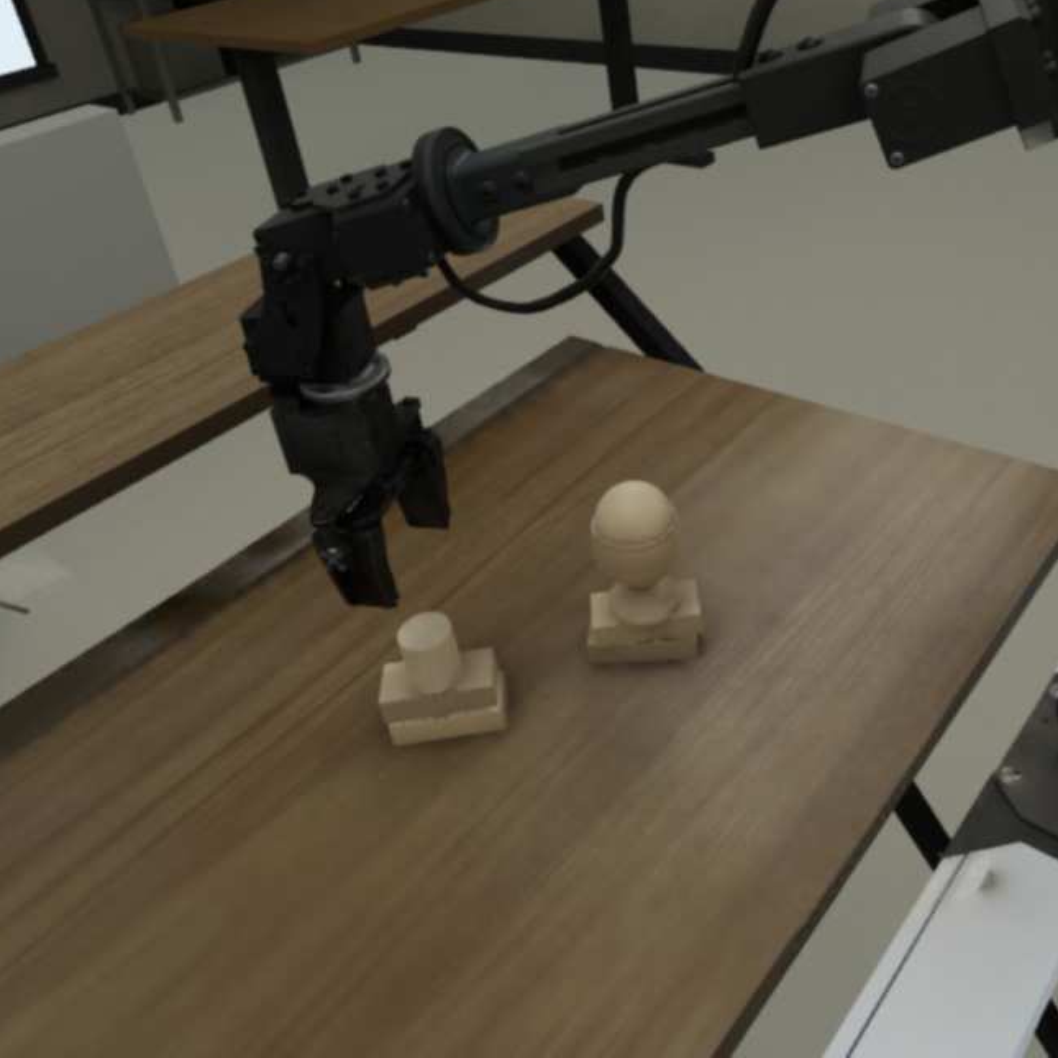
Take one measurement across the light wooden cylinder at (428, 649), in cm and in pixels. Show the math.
True size ≈ 4.2 cm
Opposite edges: (418, 613), (441, 691)
Apparent size = √((441 − 418)² + (691 − 613)²) = 81 px
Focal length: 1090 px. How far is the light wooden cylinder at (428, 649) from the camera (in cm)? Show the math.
Distance = focal length × true size ÷ apparent size = 1090 × 4.2 ÷ 81 = 56.5 cm
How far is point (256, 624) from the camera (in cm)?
67.5
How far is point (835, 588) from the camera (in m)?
0.647
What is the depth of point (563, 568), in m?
0.690
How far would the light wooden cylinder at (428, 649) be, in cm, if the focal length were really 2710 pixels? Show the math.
Distance = focal length × true size ÷ apparent size = 2710 × 4.2 ÷ 81 = 140.5 cm
